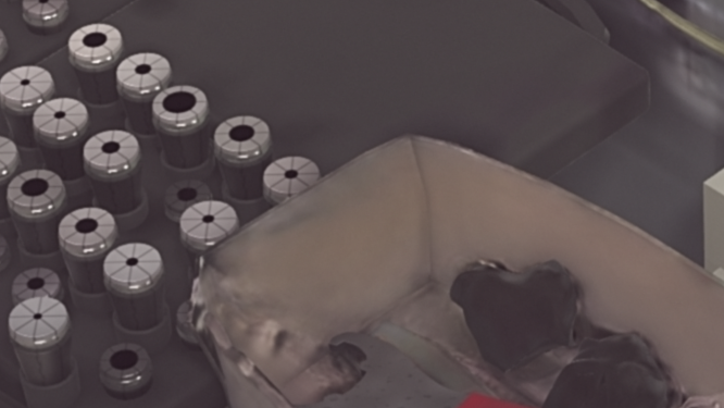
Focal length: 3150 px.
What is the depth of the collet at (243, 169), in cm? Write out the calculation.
Physical size ≈ 4.3 cm
Endpoints: (243, 116), (243, 200)
Apparent size = 200 − 116 = 84 px
Depth = focal length × physical size / apparent size = 3150 × 4.3 / 84 = 161.2 cm
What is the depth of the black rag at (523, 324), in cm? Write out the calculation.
Physical size ≈ 4.7 cm
Endpoints: (503, 271), (536, 356)
Apparent size = √((536 − 503)² + (356 − 271)²) = 91 px
Depth = focal length × physical size / apparent size = 3150 × 4.7 / 91 = 162.7 cm
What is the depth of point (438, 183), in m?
1.551
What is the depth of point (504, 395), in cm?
154.1
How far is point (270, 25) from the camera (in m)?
1.734
